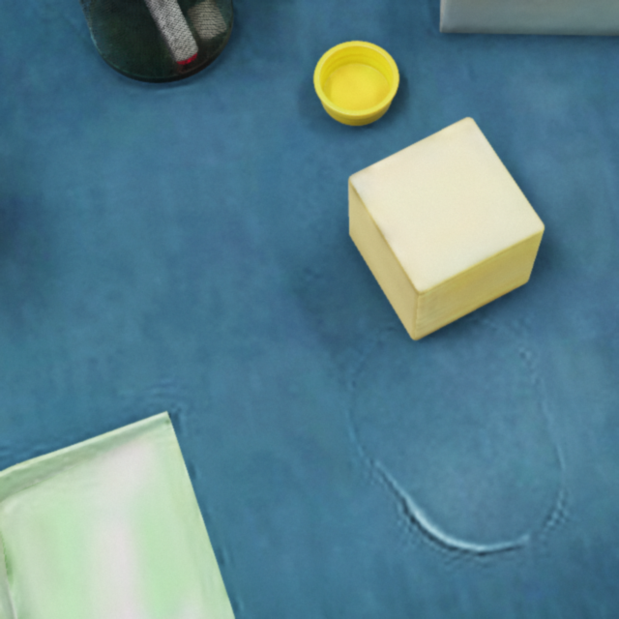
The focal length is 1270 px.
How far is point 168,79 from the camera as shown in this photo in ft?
2.405

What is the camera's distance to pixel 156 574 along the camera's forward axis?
0.640m

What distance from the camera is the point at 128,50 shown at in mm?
707

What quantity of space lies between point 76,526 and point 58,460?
0.114ft

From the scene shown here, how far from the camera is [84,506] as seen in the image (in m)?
0.653

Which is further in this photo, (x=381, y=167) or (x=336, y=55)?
(x=336, y=55)

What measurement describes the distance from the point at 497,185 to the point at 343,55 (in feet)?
0.481

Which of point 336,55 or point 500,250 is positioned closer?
point 500,250

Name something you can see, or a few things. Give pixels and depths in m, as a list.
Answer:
- black pen cup [121,53]: 0.714 m
- yellow cube [433,202]: 0.628 m
- round yellow container [369,88]: 0.730 m

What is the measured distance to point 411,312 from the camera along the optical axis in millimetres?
646

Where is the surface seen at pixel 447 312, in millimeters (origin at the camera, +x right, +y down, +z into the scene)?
(71, 2, 661)

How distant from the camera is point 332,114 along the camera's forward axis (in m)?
0.719

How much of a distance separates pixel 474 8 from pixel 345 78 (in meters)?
0.082

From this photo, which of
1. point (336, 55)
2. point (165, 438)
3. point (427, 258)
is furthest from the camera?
point (336, 55)

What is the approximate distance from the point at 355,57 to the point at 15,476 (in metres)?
0.300

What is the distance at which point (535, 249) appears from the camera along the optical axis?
0.642m

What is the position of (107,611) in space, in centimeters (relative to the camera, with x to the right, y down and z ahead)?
(-10.0, 15.0, 63.4)

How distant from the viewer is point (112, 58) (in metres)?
0.741
